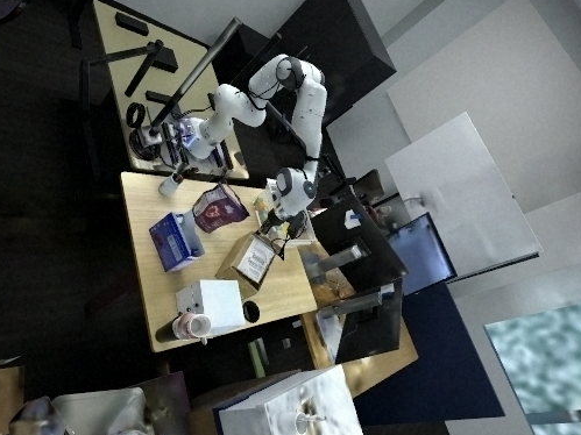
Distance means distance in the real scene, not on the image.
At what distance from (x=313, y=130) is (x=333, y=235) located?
79.6 centimetres

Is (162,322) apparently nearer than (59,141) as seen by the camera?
Yes

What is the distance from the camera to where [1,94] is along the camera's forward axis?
6.428ft

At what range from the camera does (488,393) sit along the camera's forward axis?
233.2 centimetres

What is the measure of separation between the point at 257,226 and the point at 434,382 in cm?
179.2

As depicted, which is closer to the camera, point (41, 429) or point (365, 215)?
point (41, 429)

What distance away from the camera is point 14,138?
1.907 metres

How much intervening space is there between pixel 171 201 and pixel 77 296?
87.5 cm

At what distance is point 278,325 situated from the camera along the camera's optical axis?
2760 millimetres

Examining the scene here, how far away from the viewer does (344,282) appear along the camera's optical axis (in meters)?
2.344

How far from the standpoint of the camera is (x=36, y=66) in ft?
7.203

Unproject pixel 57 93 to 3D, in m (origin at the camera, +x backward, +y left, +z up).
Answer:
(-2.223, 1.512, 0.804)

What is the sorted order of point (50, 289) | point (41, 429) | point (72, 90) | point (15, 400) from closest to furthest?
point (41, 429) → point (15, 400) → point (50, 289) → point (72, 90)

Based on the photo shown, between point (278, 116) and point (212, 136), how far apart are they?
49.5 centimetres

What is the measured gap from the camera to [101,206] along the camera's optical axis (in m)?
2.114

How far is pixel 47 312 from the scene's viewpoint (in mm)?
1673

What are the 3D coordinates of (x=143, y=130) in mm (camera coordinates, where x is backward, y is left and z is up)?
(-1443, 610, 360)
